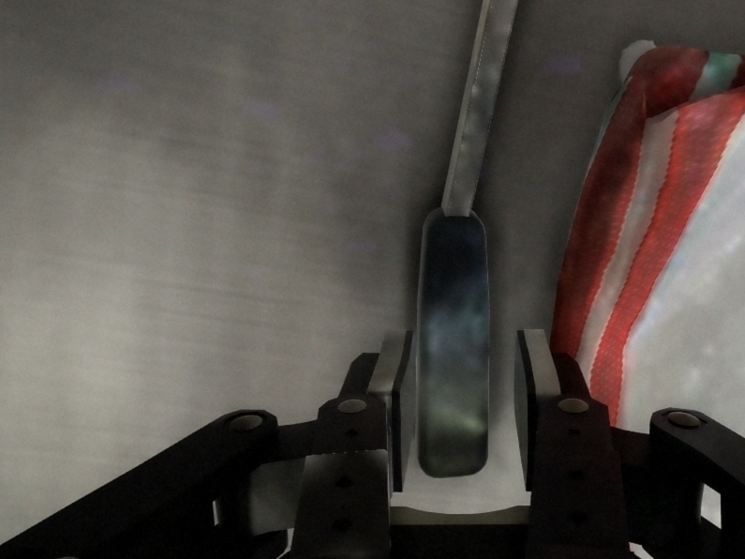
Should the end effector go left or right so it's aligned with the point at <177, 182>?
left
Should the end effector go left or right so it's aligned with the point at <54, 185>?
left
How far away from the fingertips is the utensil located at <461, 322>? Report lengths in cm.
1.2 cm
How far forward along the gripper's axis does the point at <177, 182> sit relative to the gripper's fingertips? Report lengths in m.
0.010 m
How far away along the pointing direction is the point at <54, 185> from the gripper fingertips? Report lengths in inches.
0.2 in
